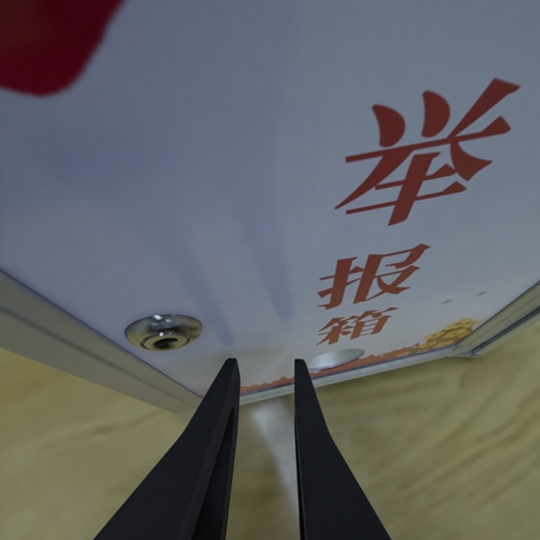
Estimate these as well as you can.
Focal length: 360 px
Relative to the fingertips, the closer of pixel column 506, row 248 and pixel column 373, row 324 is pixel column 373, row 324.
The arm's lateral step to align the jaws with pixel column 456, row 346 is 9.8 cm right.
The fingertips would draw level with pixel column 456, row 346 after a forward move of 4.8 cm.
